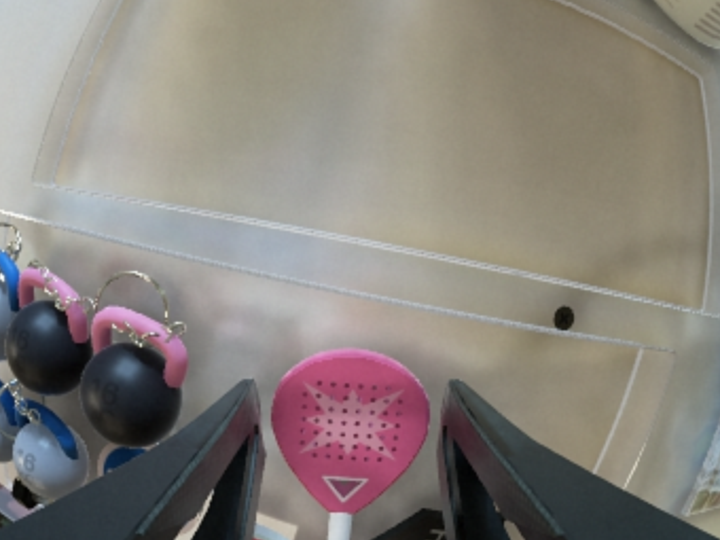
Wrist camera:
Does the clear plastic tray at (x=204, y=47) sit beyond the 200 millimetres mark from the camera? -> No.
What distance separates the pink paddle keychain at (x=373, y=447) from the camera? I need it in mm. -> 97 millimetres.
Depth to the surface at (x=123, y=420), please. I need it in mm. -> 76 millimetres.
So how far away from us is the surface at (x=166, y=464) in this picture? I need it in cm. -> 5.2 centimetres.
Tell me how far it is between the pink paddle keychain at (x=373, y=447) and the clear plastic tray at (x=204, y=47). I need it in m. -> 0.134 metres.
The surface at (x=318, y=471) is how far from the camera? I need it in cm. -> 9.7 centimetres.
